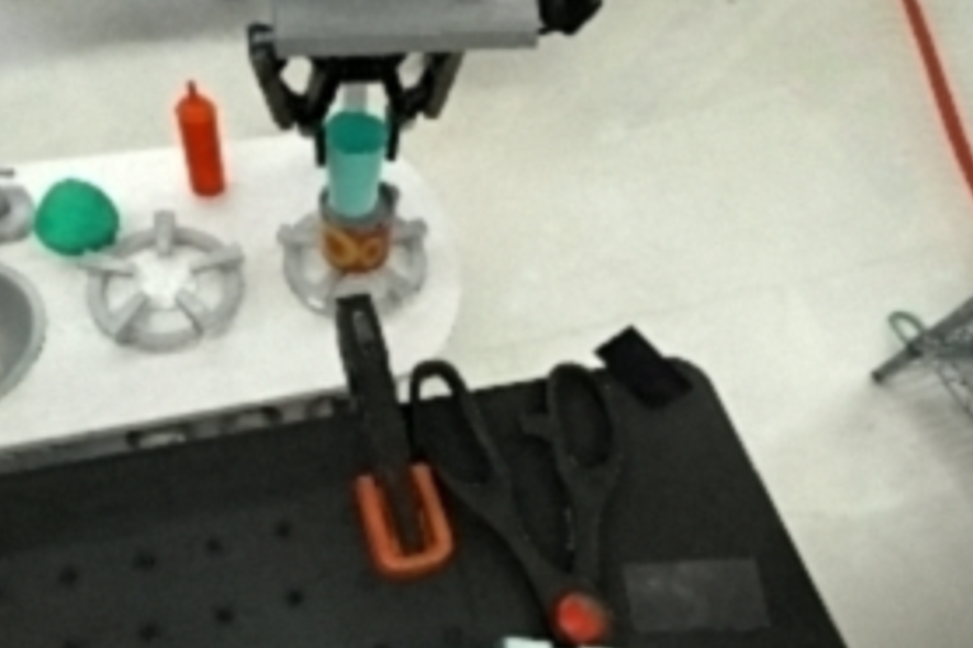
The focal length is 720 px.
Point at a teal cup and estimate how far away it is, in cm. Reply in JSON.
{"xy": [344, 166], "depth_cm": 52.2}
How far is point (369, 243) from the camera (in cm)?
59.5
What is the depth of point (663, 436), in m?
0.313
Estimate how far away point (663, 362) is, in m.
0.330
